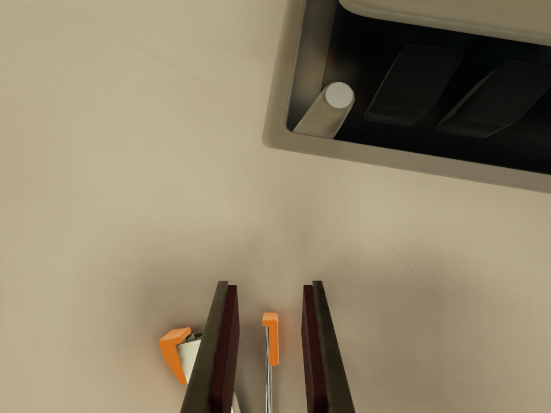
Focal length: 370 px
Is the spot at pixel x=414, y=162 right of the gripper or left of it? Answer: right
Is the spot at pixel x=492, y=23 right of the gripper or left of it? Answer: right
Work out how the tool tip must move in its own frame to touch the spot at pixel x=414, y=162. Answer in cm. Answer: right by 6.9 cm / up by 3.0 cm / forward by 6.7 cm
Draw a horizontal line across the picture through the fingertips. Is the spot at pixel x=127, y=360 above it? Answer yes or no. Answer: no
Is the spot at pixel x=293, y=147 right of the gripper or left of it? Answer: right
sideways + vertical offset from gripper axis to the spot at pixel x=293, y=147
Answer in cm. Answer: right by 1.1 cm / up by 3.6 cm
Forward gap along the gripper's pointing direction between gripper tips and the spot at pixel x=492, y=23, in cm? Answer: 4.1 cm
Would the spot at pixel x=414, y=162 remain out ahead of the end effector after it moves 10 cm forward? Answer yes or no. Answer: no
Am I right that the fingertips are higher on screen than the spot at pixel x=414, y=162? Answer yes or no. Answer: no
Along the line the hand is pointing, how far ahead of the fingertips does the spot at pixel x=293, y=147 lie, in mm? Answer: 71 mm
